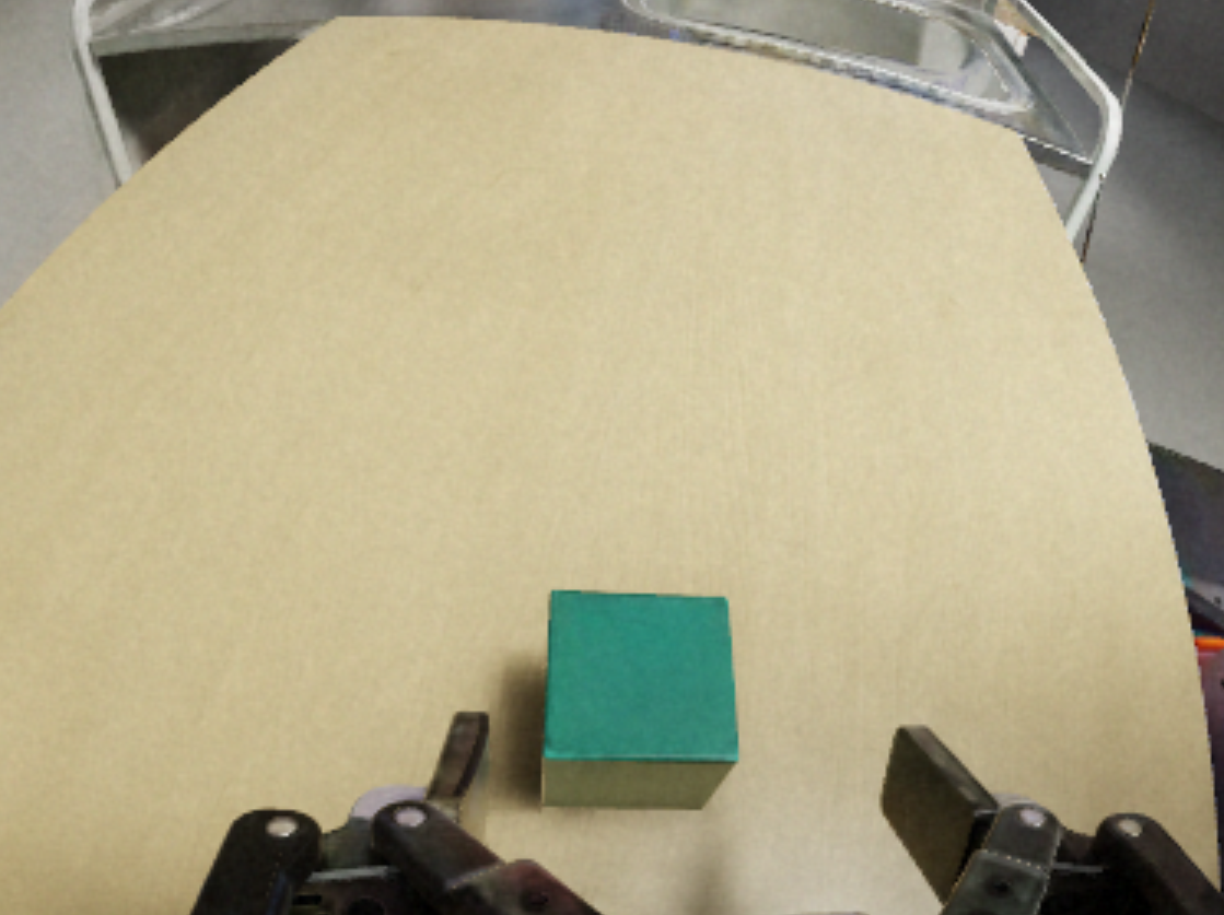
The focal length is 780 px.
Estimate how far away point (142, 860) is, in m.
0.212
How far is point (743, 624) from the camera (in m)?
0.270
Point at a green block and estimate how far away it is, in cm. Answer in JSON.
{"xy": [667, 654], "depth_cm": 20.6}
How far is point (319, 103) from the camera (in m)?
0.482
